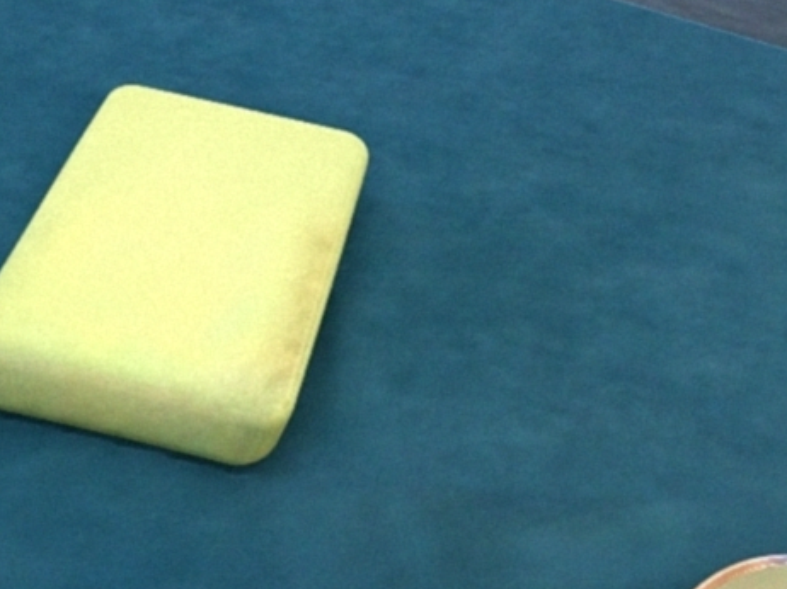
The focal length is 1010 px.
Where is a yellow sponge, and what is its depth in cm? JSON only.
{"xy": [169, 189], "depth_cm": 25.0}
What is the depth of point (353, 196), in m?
0.258
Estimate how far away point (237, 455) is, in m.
0.218
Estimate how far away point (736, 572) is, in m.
0.197
